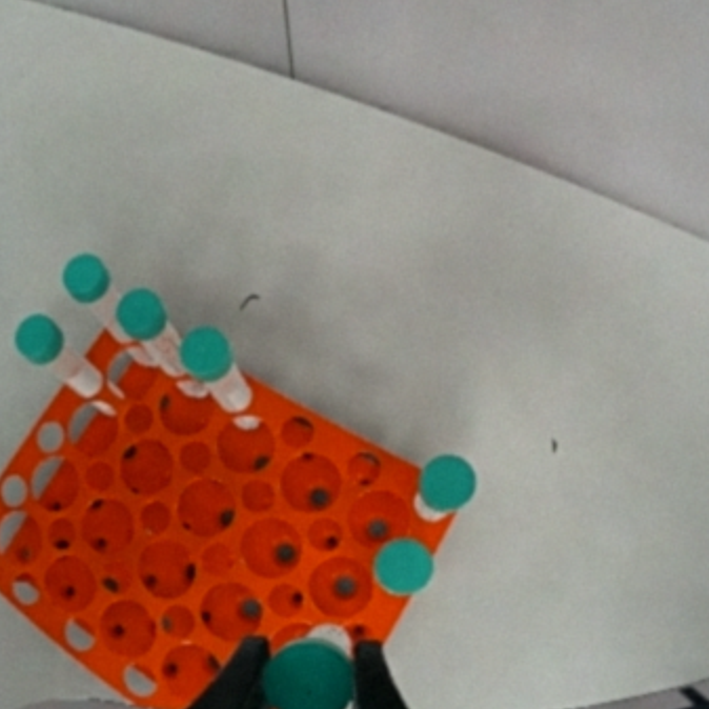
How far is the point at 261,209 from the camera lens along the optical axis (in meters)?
0.410

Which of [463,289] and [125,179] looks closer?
[463,289]

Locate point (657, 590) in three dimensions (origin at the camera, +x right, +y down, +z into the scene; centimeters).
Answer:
(17.1, 14.4, 31.0)

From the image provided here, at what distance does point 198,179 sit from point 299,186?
76mm

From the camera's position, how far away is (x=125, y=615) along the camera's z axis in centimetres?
30.5

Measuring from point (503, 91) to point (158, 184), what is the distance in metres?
0.259

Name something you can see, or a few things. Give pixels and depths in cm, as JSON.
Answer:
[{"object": "orange test tube rack", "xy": [221, 554], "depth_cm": 31.9}]

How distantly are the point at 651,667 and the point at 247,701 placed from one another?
11.14 inches

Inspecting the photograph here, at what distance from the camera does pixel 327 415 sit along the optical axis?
0.357m

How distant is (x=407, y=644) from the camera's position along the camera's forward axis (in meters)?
0.308

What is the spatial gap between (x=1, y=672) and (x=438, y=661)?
25.5 centimetres

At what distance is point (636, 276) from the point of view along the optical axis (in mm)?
383

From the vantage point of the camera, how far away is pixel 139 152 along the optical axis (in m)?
0.433

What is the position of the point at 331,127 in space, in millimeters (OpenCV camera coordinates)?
(-18, -170, 436)

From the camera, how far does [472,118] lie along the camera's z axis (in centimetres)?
42.3

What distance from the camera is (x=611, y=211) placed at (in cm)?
40.3

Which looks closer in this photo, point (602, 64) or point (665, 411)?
point (602, 64)

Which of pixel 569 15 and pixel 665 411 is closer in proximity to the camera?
pixel 569 15
